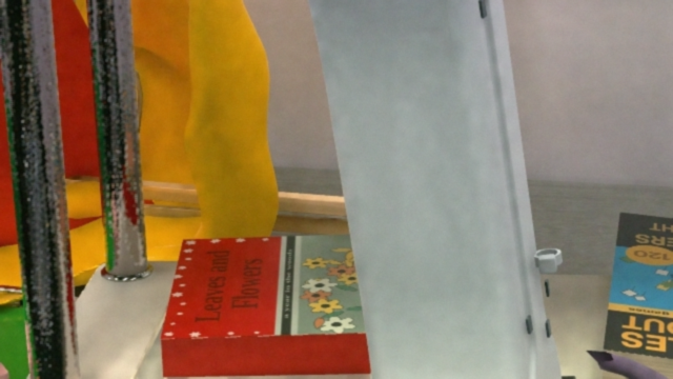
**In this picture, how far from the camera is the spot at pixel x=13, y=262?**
Roughly 42.4in

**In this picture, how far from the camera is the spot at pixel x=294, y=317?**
Roughly 30.8in

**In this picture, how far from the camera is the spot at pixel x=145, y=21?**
Roughly 47.5in

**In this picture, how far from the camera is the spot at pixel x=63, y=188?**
Roughly 28.1in

